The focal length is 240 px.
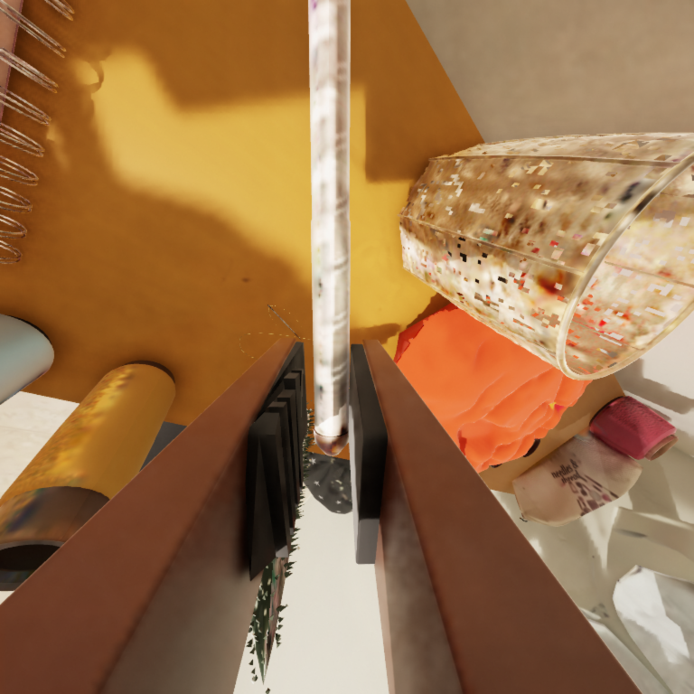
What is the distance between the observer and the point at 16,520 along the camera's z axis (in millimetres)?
77

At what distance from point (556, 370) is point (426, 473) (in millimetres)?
274

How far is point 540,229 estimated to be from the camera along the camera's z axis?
3.34 inches

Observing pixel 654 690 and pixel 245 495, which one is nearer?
pixel 245 495

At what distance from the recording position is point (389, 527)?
0.028 m

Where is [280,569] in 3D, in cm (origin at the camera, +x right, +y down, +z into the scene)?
(-2.8, 9.4, 10.1)

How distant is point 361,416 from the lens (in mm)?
33

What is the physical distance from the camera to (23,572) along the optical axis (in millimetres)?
84

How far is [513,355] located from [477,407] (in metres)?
0.056

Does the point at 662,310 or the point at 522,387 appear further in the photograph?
the point at 522,387

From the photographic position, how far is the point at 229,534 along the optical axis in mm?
25

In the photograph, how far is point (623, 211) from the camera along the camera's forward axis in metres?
0.068

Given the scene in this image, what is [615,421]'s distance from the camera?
43.1 cm

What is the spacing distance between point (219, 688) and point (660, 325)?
185 mm

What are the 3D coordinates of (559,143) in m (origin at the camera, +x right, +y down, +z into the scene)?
(0.087, -0.083, 0.098)

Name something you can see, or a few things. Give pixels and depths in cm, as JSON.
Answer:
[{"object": "pink spiral notebook", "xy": [10, 25], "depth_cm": 8.9}, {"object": "speckled beige container", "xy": [469, 191], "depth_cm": 11.7}, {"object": "pink thread cone", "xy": [648, 434], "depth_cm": 39.8}, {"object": "beige pouch", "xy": [573, 481], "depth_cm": 44.6}, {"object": "white pen", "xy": [332, 32], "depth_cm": 4.9}]

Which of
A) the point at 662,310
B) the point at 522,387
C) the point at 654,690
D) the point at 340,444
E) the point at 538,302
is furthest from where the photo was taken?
the point at 654,690
